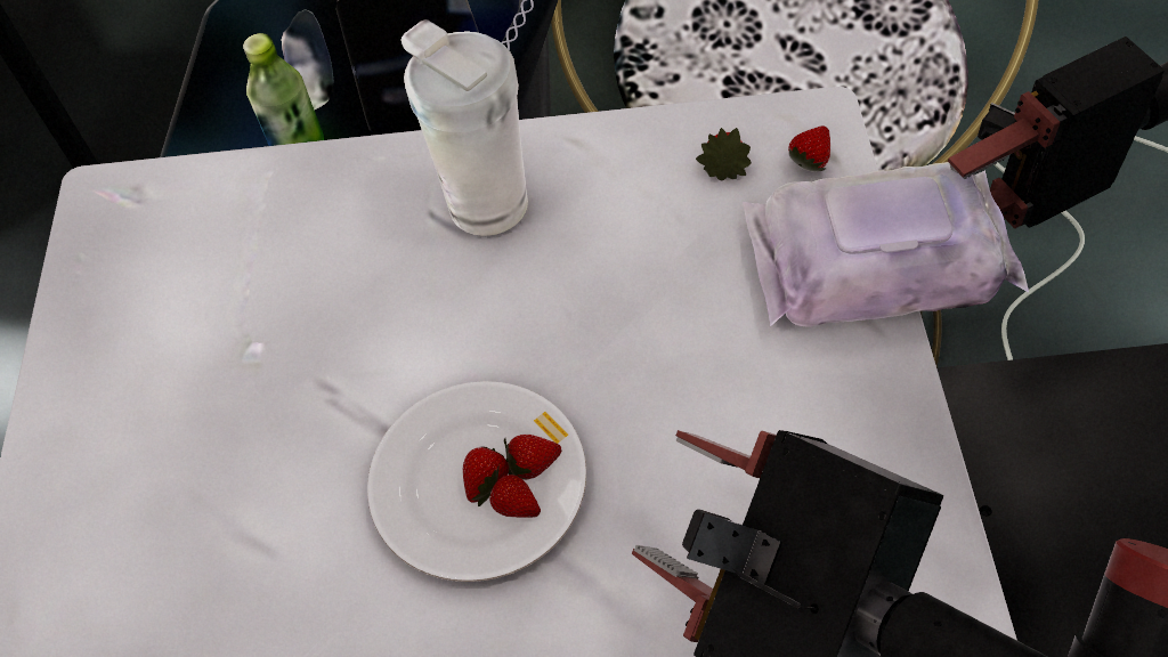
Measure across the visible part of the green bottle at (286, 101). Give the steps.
Actual size ≈ 6.2 cm
Edge pixels: (255, 114), (307, 94)
Apparent size = sqrt((307 - 255)^2 + (114 - 94)^2) = 56 px
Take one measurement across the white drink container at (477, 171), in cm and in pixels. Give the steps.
Actual size ≈ 6.8 cm
Edge pixels: (439, 180), (523, 162)
Apparent size = sqrt((523 - 439)^2 + (180 - 162)^2) = 86 px
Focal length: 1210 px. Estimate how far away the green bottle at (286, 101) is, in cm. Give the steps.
Depth = focal length * actual size / apparent size = 1210 * 6.2 / 56 = 134.0 cm
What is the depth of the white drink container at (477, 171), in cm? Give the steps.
Depth = focal length * actual size / apparent size = 1210 * 6.8 / 86 = 95.7 cm
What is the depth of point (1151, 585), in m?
0.51
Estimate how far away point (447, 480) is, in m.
0.88
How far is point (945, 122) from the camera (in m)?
1.39
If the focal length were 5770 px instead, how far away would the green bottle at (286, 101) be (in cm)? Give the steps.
Depth = focal length * actual size / apparent size = 5770 * 6.2 / 56 = 638.8 cm
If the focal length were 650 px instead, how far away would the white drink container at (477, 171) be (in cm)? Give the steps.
Depth = focal length * actual size / apparent size = 650 * 6.8 / 86 = 51.4 cm
